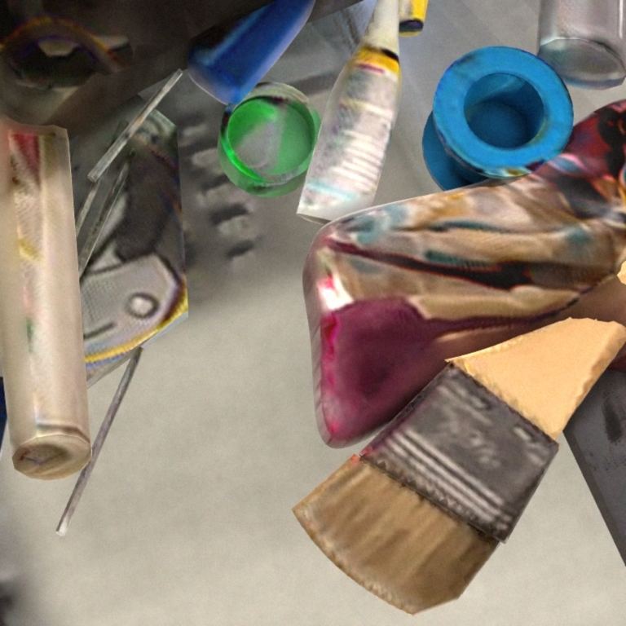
From the viewpoint of this photo, the blue cylinder @ (246, 58) is 47 centimetres away.
The z-distance from the camera to the green cylinder @ (275, 134) is 48 centimetres.
Seen from the camera, the paint brush @ (426, 535) lies at a depth of 43 centimetres.
The thin metal rod @ (100, 437) appears at a camera distance of 44 centimetres.
The straight-line distance between the paint brush @ (426, 535) and the green cylinder @ (275, 134) is 13 centimetres.
The depth of the blue spool @ (483, 129) is 49 centimetres.
Measured point to point, the thin metal rod @ (100, 437) and the blue cylinder @ (246, 58) are 12 centimetres apart.
The range from the camera to the spot at pixel (351, 513) is 44 centimetres.
